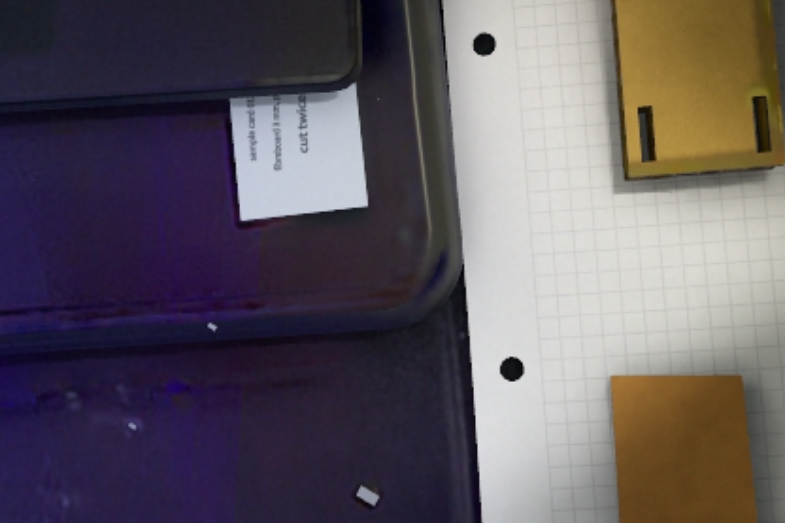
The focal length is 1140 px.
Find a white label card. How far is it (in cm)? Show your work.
Location: (306, 131)
Opposite edges: (236, 159), (362, 145)
Span in the image = sqrt((362 - 236)^2 + (159 - 145)^2) = 127 px
Real span ≈ 3.0 cm
Distance from the camera = focal length * real span / span in the image = 1140 * 3.0 / 127 = 26.9 cm
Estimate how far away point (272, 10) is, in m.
0.26
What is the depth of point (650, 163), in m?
0.27
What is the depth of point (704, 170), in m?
0.27
